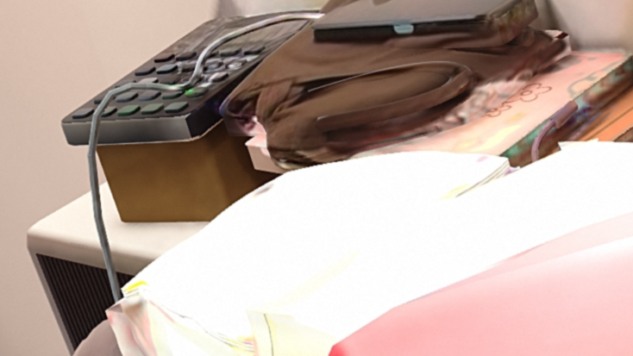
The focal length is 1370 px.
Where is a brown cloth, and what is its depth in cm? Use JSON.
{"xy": [325, 126], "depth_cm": 88.6}
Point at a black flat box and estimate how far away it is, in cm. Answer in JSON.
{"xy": [444, 18], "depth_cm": 94.9}
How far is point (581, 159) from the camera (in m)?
0.402
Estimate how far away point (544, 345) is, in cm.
23.6
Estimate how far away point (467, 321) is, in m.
0.236
